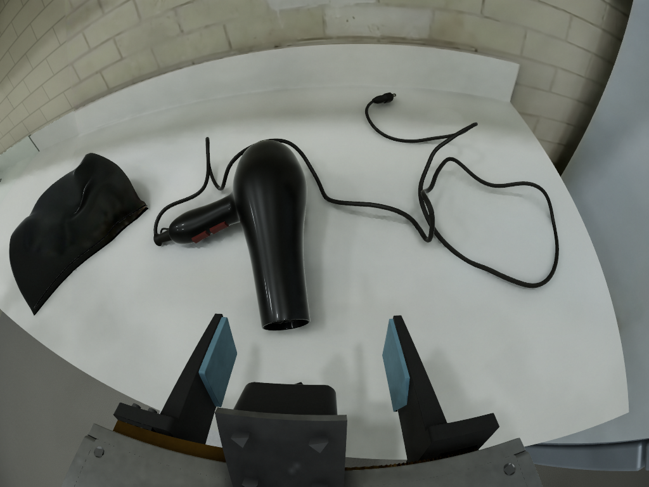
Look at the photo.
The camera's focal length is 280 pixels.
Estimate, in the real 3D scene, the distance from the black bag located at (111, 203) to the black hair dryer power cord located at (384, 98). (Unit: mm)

501 mm

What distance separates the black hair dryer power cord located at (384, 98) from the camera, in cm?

46.3 cm

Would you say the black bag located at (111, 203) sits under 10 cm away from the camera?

no

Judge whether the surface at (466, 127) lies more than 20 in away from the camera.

no

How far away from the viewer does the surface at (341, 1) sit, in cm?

39.3 cm

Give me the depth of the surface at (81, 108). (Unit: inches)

23.2 in

